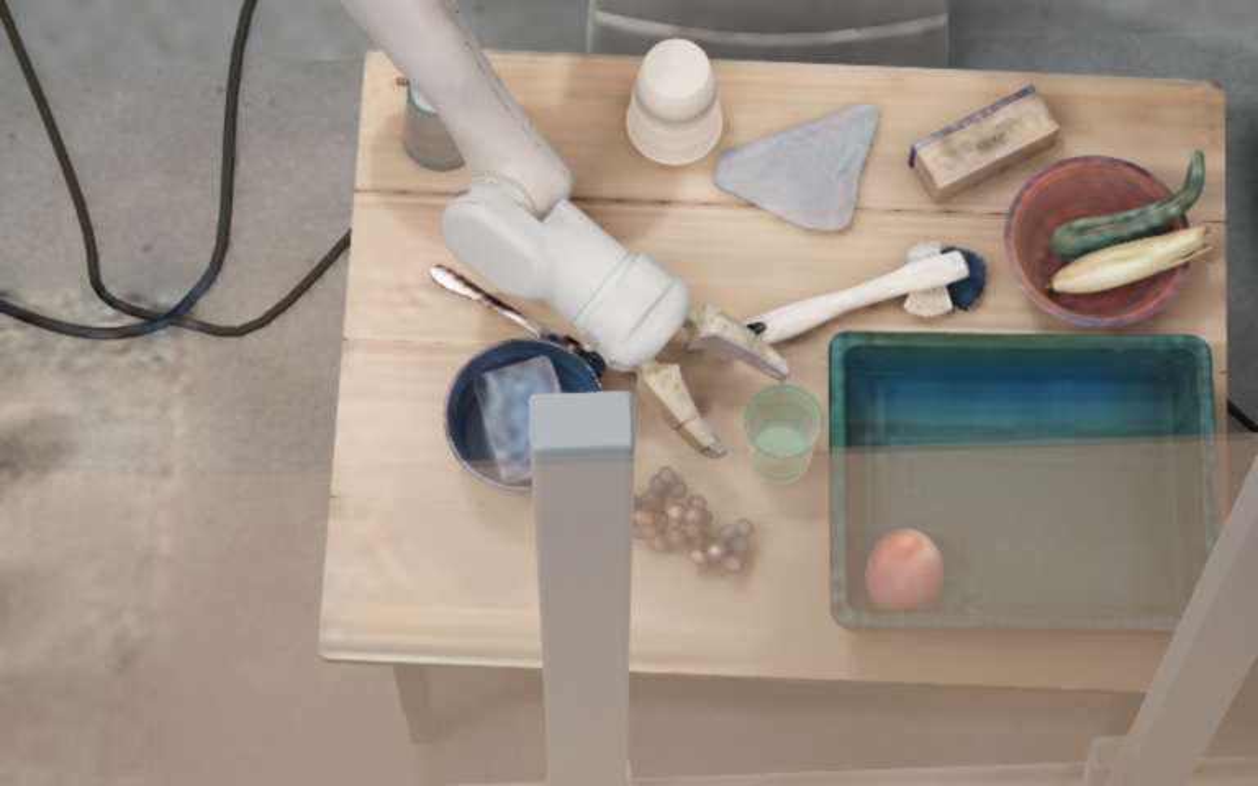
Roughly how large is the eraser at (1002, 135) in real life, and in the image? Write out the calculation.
True size: about 13.4 cm
Edges: (917, 178), (1049, 112)
Apparent size = sqrt((1049 - 917)^2 + (178 - 112)^2) = 148 px
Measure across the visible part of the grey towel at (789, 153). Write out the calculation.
True size: about 10.9 cm
Edges: (746, 142), (861, 172)
Apparent size = sqrt((861 - 746)^2 + (172 - 142)^2) = 119 px
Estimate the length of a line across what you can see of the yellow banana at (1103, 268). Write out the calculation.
True size: about 14.7 cm
Edges: (1045, 286), (1203, 240)
Apparent size = sqrt((1203 - 1045)^2 + (286 - 240)^2) = 165 px
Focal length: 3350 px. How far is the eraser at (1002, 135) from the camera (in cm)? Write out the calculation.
Depth = focal length * true size / apparent size = 3350 * 13.4 / 148 = 303.3 cm
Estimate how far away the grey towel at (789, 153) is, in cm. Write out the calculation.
Depth = focal length * true size / apparent size = 3350 * 10.9 / 119 = 306.8 cm
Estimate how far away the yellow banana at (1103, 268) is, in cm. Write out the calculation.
Depth = focal length * true size / apparent size = 3350 * 14.7 / 165 = 298.5 cm
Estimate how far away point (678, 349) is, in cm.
299.4
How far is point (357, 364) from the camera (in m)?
2.988
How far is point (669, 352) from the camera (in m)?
2.993
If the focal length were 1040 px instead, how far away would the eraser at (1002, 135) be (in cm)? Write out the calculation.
Depth = focal length * true size / apparent size = 1040 * 13.4 / 148 = 94.2 cm
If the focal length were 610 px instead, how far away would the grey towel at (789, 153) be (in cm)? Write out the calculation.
Depth = focal length * true size / apparent size = 610 * 10.9 / 119 = 55.9 cm
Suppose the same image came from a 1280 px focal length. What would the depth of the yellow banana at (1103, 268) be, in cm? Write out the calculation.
Depth = focal length * true size / apparent size = 1280 * 14.7 / 165 = 114.0 cm
